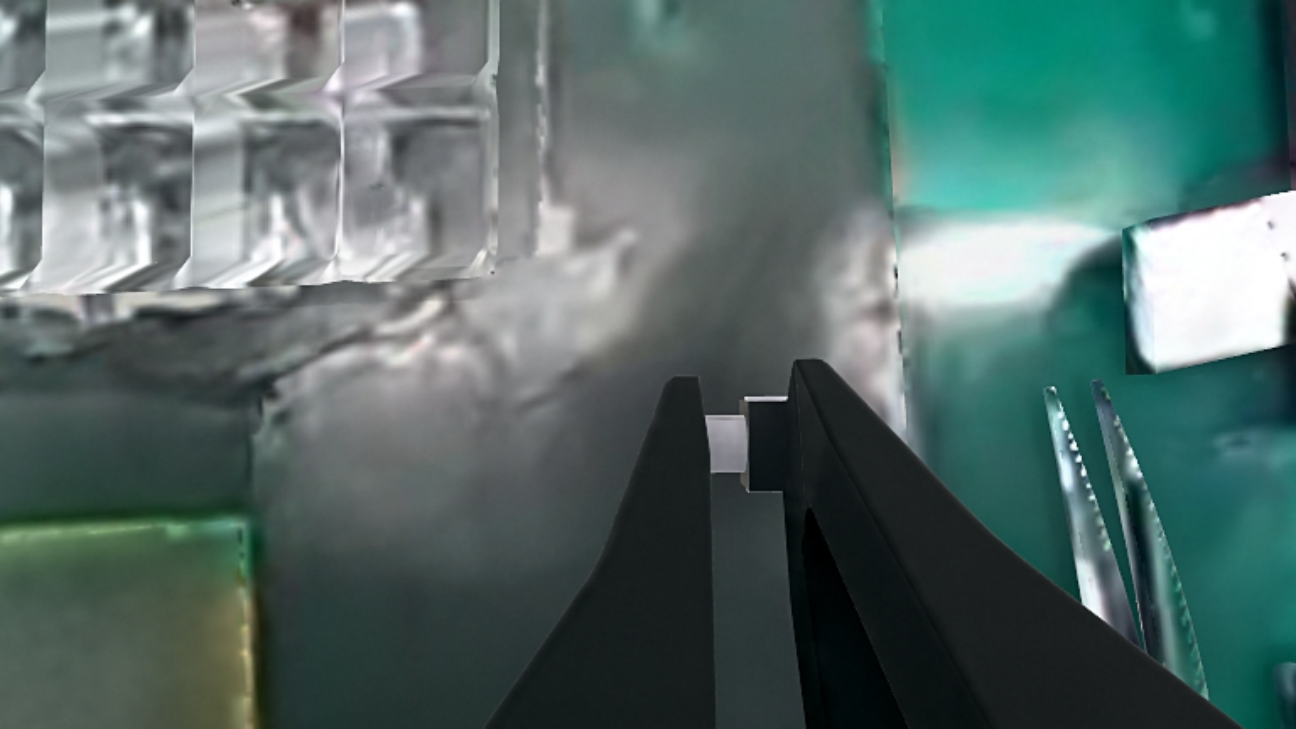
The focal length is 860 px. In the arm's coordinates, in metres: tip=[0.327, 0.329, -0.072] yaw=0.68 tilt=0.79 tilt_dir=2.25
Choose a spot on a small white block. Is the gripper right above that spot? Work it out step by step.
Small white block: at (1182, 272)
Going straight down, the gripper lands at: (721, 408)
Offset right in the picture ≈ 0.060 m
Offset up in the picture ≈ 0.018 m
Picture right, in the arm's axes = (cos(yaw), sin(yaw)) = (cos(0.68), sin(0.68)) = (0.778, 0.629)
Picture up, in the arm's axes = (-sin(yaw), cos(yaw)) = (-0.629, 0.778)
Move = offset right · picture right + offset up · picture up = 0.060 · (0.778, 0.629) + 0.018 · (-0.629, 0.778) = (0.035, 0.052) m
Target = tip + move = (0.327, 0.329) + (0.035, 0.052) = (0.362, 0.381) m
Length of the move = √(0.035² + 0.052²) = 0.063 m
Lined up (within 0.02 m)? 0.063 ≥ 0.02, so no
